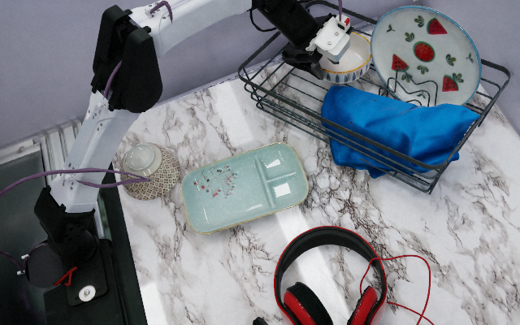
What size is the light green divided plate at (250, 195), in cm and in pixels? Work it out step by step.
True size ≈ 22.1 cm
Edge pixels: (183, 207), (302, 168)
Size in pixels = √((302 − 183)² + (207 − 168)²) = 125 px
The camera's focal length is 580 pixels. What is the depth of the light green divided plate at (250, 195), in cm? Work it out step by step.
Distance from the camera = focal length × true size / size in pixels = 580 × 22.1 / 125 = 102.5 cm
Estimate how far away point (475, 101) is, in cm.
107.1
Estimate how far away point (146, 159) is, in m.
1.055
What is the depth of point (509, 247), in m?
0.925
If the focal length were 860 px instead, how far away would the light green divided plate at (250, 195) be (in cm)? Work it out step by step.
Distance from the camera = focal length × true size / size in pixels = 860 × 22.1 / 125 = 152.0 cm
